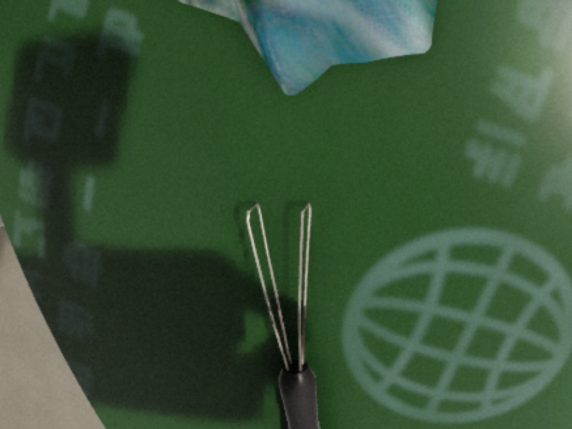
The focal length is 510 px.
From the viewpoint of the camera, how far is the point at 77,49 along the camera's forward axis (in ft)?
0.554

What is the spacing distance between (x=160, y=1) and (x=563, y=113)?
0.135 metres

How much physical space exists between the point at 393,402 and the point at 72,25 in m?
0.179

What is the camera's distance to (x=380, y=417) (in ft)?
0.597

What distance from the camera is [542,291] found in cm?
15.4

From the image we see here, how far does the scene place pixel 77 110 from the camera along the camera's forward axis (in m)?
0.175

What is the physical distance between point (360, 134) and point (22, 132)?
131mm

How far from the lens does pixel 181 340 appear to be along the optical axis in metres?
0.191

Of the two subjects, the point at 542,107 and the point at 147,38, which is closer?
the point at 542,107

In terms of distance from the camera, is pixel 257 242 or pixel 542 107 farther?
pixel 257 242

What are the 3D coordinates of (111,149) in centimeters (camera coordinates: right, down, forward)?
(-6.3, -2.2, 17.6)

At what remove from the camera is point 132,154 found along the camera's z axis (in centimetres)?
17.4

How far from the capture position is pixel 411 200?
15.6cm

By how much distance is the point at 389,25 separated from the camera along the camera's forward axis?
0.135 meters

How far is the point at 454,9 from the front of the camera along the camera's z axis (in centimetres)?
13.7

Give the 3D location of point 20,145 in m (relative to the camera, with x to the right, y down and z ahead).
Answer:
(-0.107, -0.024, 0.186)

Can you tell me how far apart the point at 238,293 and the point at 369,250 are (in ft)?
0.161

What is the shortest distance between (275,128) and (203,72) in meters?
0.030

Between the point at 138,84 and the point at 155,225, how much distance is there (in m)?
0.049

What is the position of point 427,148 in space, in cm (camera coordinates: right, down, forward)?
(4.3, -2.0, 15.1)
